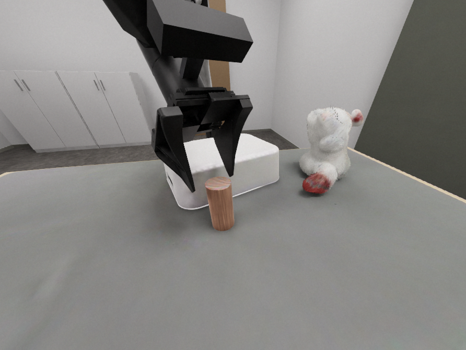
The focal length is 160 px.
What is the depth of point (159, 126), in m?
0.169
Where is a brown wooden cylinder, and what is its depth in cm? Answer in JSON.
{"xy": [224, 210], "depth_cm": 27.3}
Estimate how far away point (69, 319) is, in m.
0.190
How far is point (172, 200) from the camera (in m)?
0.380
